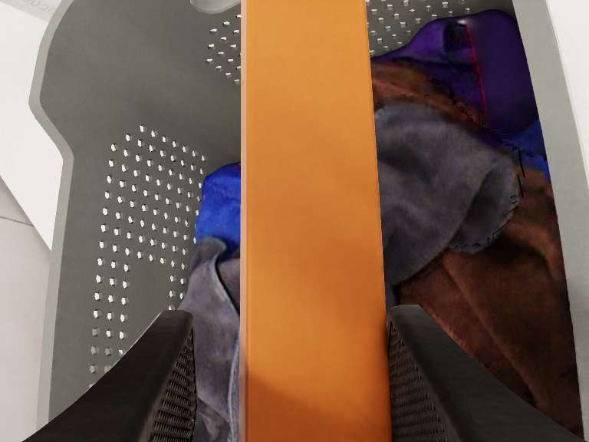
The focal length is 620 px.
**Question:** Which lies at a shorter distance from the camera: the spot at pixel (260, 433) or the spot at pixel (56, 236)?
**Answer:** Looks like the spot at pixel (260, 433).

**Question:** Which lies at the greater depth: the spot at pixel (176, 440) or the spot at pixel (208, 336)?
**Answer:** the spot at pixel (208, 336)

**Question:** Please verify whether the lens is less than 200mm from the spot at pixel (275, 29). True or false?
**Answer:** True.

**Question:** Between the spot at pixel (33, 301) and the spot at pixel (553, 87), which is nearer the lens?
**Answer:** It looks like the spot at pixel (553, 87) is nearer.

